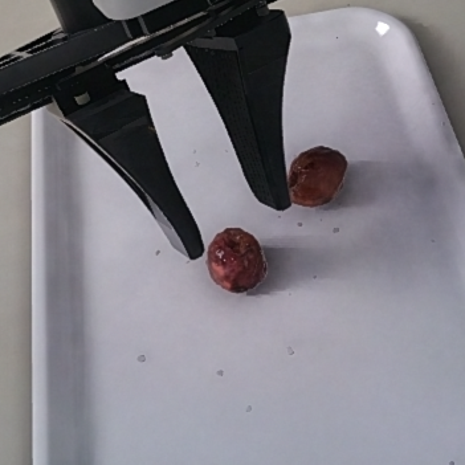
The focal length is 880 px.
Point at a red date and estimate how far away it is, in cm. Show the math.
Position in the image: (247, 260)
Opposite edges: (222, 231), (247, 290)
Size in the image = sqrt((247 - 222)^2 + (290 - 231)^2) = 64 px
True size ≈ 2.6 cm
Distance = focal length * true size / size in the image = 880 * 2.6 / 64 = 35.8 cm
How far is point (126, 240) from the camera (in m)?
0.390
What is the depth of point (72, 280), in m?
0.379
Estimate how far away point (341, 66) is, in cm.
44.4
